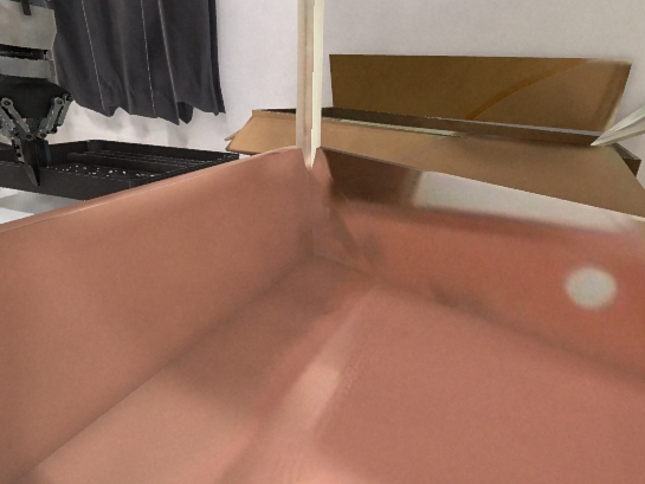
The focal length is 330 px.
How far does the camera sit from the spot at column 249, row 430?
About 148 mm.
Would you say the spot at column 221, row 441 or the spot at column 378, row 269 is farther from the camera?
The spot at column 378, row 269.
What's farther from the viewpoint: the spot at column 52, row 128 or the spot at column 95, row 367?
The spot at column 52, row 128.
